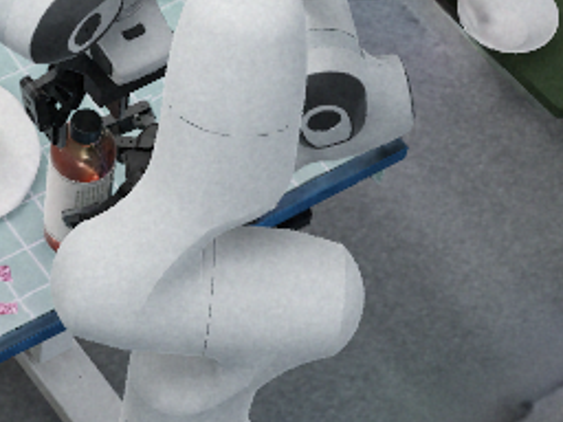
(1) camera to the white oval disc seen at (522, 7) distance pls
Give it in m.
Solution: Roughly 3.66 m from the viewpoint.
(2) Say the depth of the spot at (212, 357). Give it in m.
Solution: About 2.29 m.
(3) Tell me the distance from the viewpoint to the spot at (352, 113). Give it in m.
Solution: That's 2.53 m.
